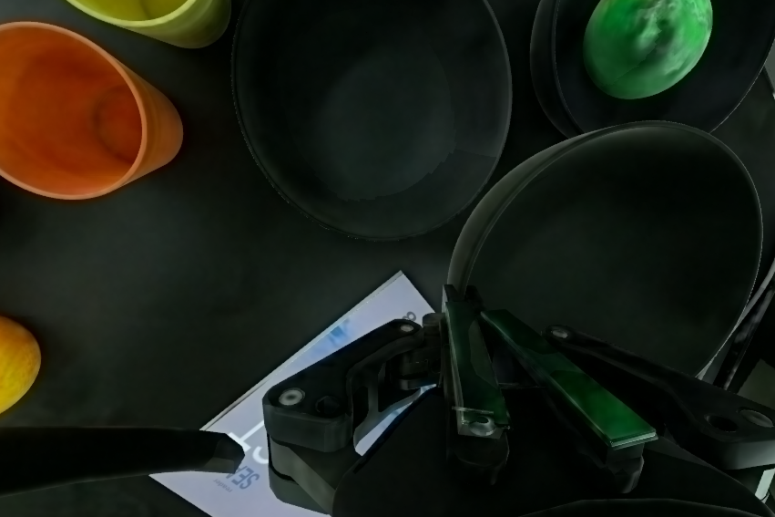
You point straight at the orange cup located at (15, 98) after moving 0.23 metres left and 0.10 metres up.
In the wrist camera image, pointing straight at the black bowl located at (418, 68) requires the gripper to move up.
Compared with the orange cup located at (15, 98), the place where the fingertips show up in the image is lower.
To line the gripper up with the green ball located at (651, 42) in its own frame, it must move 0.14 metres up.
